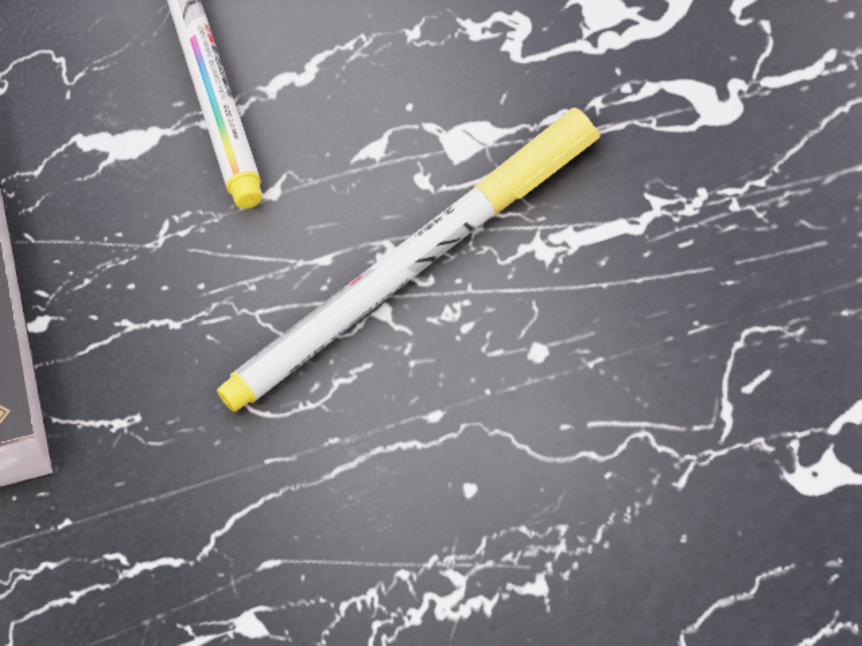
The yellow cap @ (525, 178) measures 0.012 meters across.
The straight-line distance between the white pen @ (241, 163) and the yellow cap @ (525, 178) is 0.088 meters.
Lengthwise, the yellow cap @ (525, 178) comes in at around 0.040 meters.
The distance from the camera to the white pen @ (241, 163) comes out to 0.927 meters.
